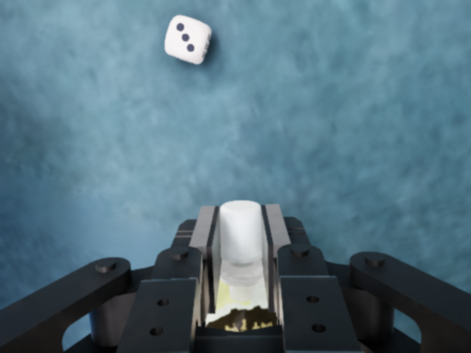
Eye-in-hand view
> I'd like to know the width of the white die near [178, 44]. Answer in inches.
0.8 inches
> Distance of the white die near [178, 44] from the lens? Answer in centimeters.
18.8 centimeters
